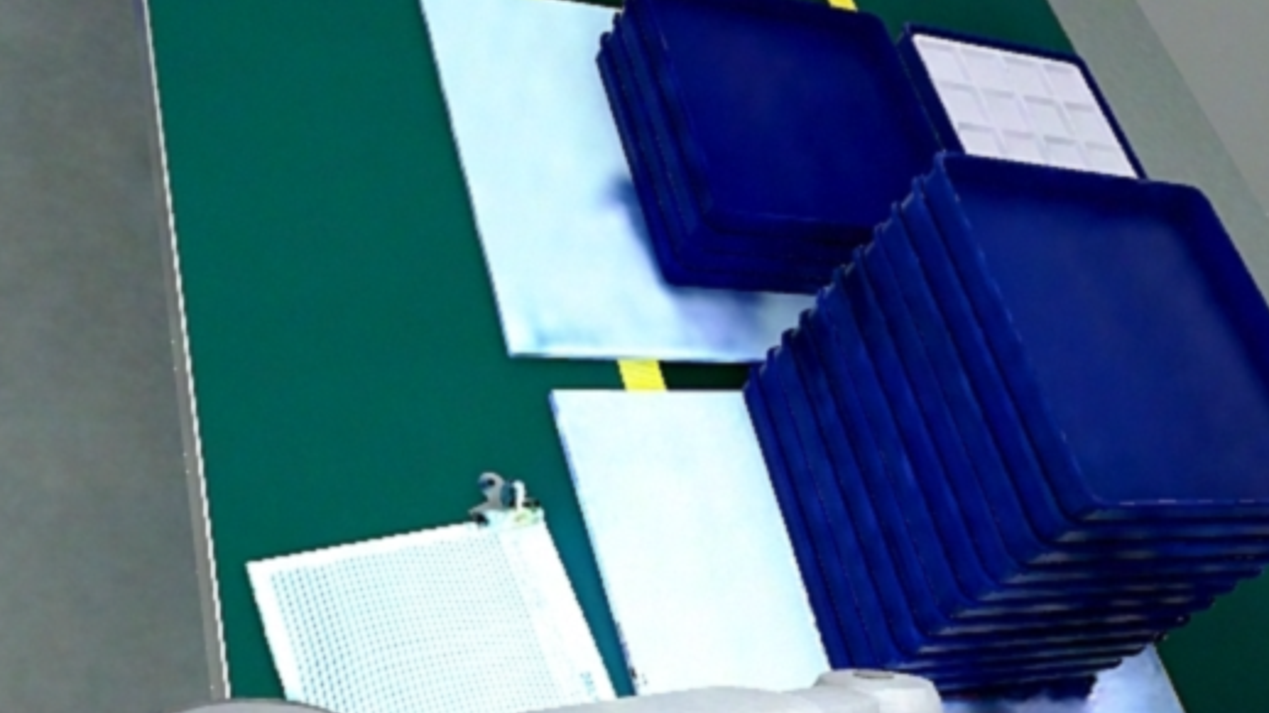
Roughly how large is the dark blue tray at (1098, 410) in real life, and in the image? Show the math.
Real size ≈ 42.1 cm
Edges: (791, 544), (1255, 281)
Size in the image = √((1255 − 791)² + (544 − 281)²) = 533 px
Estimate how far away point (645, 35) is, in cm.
139.5
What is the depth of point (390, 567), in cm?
104.6
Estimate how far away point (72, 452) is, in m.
1.80
